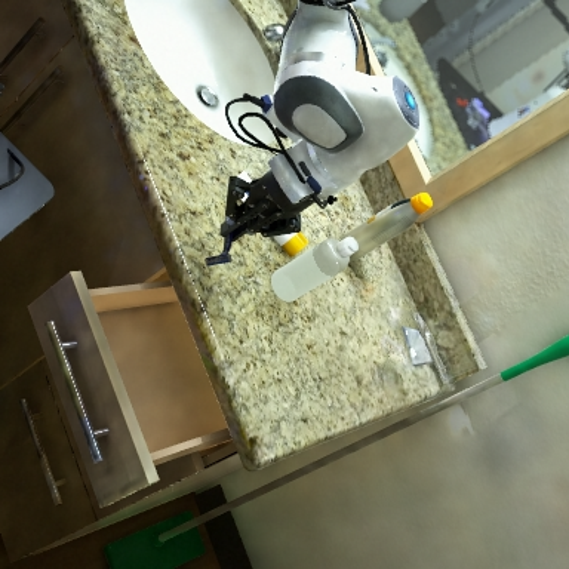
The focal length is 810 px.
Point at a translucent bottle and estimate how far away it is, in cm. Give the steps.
Location: (300, 276)
Endpoints: (299, 255), (318, 285)
Span in pixels = √((318 - 299)² + (285 - 255)²) = 36 px
Physical span ≈ 5.6 cm
Distance from the camera = focal length × physical span / span in pixels = 810 × 5.6 / 36 = 126.0 cm
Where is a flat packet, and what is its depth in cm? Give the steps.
Location: (417, 347)
Endpoints: (413, 328), (423, 364)
Span in pixels = √((423 - 413)² + (364 - 328)²) = 37 px
Physical span ≈ 7.2 cm
Distance from the camera = focal length × physical span / span in pixels = 810 × 7.2 / 37 = 157.6 cm
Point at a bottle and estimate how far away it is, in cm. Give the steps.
Location: (372, 237)
Endpoints: (372, 216), (387, 241)
Span in pixels = √((387 - 372)² + (241 - 216)²) = 29 px
Physical span ≈ 5.3 cm
Distance from the camera = focal length × physical span / span in pixels = 810 × 5.3 / 29 = 148.0 cm
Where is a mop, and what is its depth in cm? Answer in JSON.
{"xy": [151, 551], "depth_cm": 186.4}
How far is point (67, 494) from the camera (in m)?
1.437
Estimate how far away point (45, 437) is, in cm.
146.0
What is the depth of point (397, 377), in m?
1.467
